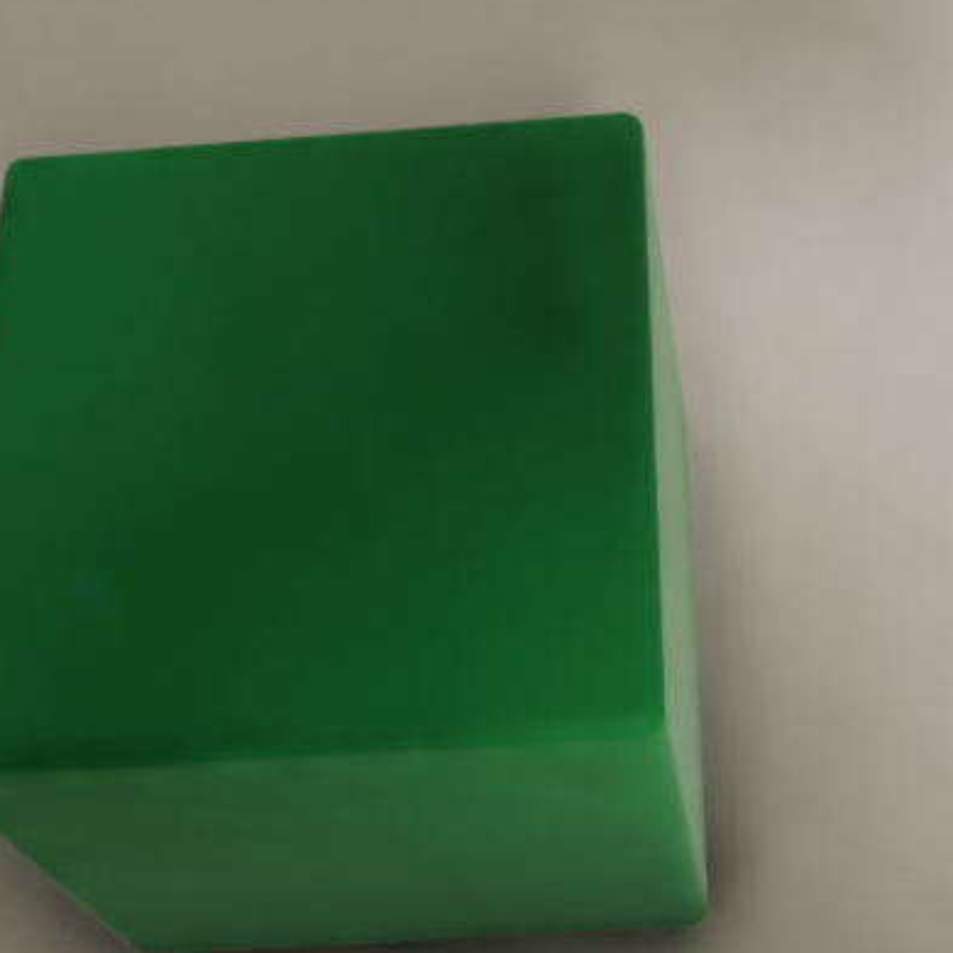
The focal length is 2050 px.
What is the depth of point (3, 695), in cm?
13.5
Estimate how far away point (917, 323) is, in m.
0.201
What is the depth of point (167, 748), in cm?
13.3
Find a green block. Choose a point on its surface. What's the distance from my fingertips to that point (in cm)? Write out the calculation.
Where the fingertips would meet: pixel (680, 798), depth ≈ 8.5 cm
Green block: pixel (250, 712), depth ≈ 13.3 cm
Ahead = object depth - fingertip depth = 13.3 - 8.5 = 4.8 cm
Right of the fingertips ≈ -2.7 cm
Down from the fingertips ≈ 0.5 cm
Total distance = sqrt(ahead^2 + right^2 + down^2) = sqrt(4.8^2 + (-2.7)^2 + 0.5^2) = 5.5 cm
